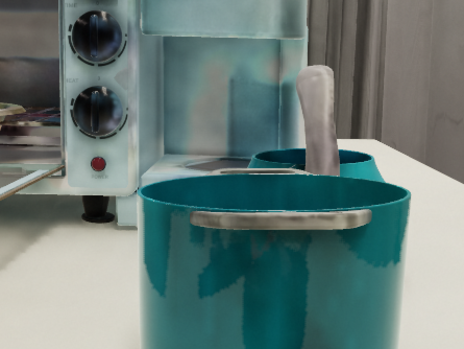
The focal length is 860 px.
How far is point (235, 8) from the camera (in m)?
0.628
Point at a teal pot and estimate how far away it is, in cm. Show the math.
Location: (304, 268)
Edges: (138, 291), (404, 286)
Size in pixels = sqrt((404 - 138)^2 + (291 - 286)^2) = 266 px
True size: about 10.5 cm
Distance = focal length * true size / size in pixels = 860 * 10.5 / 266 = 33.9 cm
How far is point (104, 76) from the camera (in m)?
0.638
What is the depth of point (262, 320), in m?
0.314
